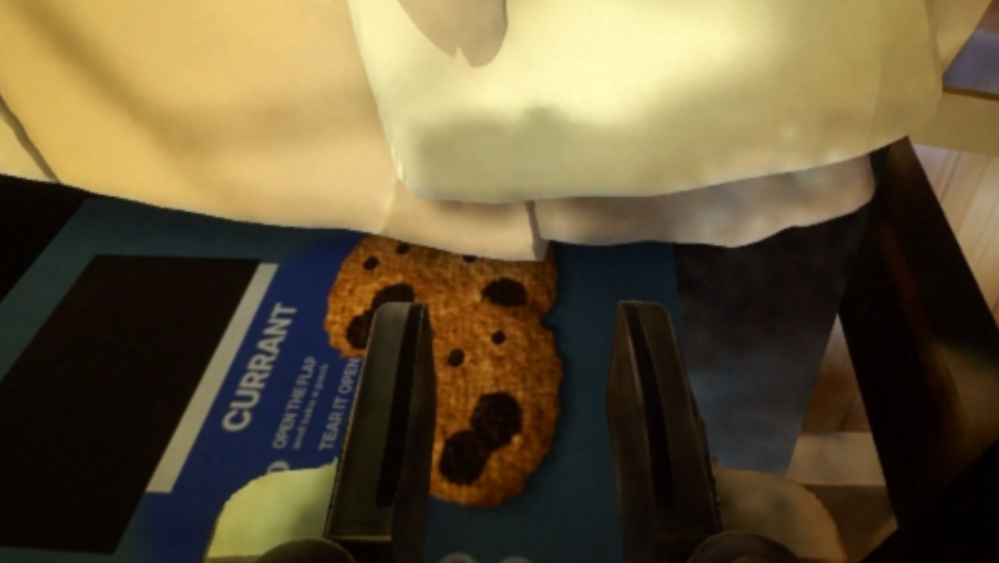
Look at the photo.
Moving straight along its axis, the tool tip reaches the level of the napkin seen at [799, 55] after 6.4 centimeters.
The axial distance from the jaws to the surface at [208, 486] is 2.6 centimeters.
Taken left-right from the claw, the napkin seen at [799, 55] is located 5.5 centimeters to the right.
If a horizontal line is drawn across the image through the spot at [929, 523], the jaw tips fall above it.
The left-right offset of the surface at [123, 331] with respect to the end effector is 11.0 centimeters to the left.
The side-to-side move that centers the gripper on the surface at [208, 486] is 7.1 centimeters to the left.
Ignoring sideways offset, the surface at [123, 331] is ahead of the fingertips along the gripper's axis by 7.5 centimeters.
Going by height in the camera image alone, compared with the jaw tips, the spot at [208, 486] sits lower.
